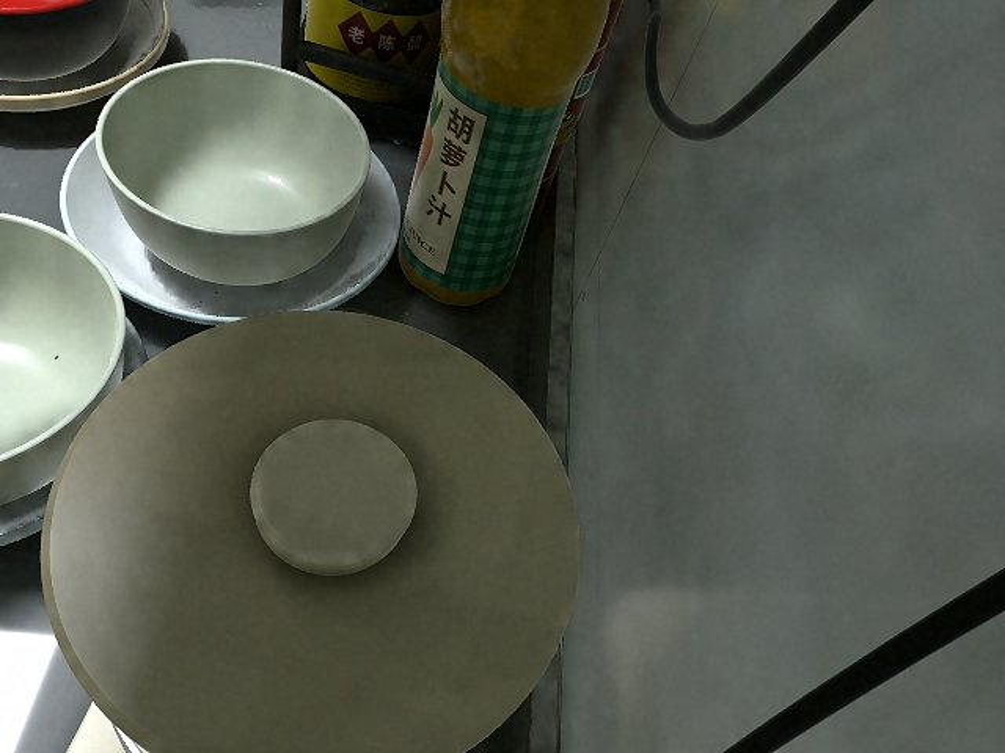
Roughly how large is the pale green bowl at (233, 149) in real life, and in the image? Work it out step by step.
Real size ≈ 14.3 cm
Opposite edges: (105, 172), (369, 172)
Size in pixels = 369 − 105 = 264 px
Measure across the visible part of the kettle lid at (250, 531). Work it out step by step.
Real size ≈ 14.7 cm
Opposite edges: (42, 531), (579, 531)
Size in pixels = 579 − 42 = 537 px
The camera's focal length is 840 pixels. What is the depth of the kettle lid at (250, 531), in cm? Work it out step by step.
Distance from the camera = focal length × real size / size in pixels = 840 × 14.7 / 537 = 23.0 cm
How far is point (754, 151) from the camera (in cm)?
28.1
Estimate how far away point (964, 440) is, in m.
0.155
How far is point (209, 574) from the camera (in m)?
0.219
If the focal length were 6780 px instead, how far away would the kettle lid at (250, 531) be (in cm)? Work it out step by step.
Distance from the camera = focal length × real size / size in pixels = 6780 × 14.7 / 537 = 185.6 cm
